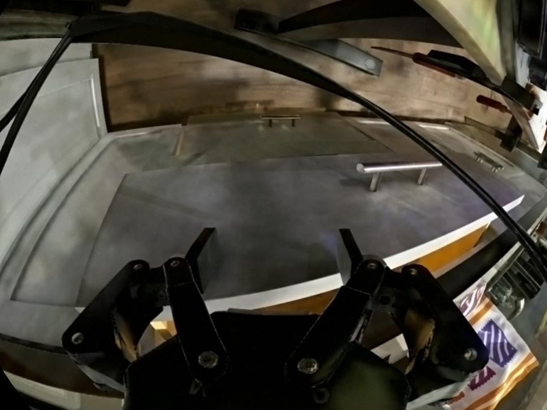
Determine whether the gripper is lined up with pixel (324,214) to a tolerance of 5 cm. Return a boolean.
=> true
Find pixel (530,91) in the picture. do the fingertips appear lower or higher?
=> lower
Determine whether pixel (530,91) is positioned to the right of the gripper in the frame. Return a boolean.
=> true
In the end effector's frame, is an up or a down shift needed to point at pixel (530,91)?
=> up
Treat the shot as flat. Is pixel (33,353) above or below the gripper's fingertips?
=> below
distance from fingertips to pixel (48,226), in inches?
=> 17.6
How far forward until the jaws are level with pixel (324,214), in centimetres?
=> 4.3
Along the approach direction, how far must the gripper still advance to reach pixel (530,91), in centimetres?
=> 2.9
